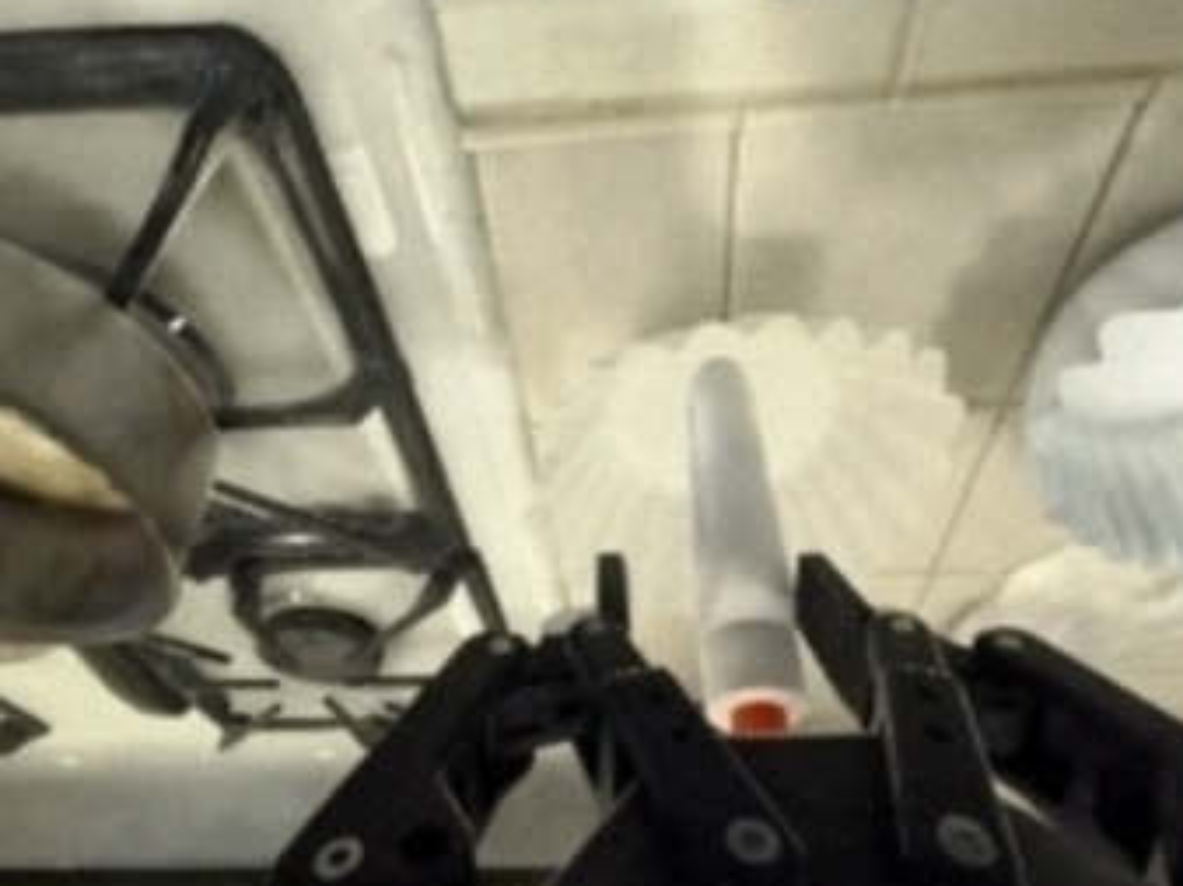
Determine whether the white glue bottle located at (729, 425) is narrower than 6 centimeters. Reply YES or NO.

YES

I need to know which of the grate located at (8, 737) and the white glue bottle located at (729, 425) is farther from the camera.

the grate

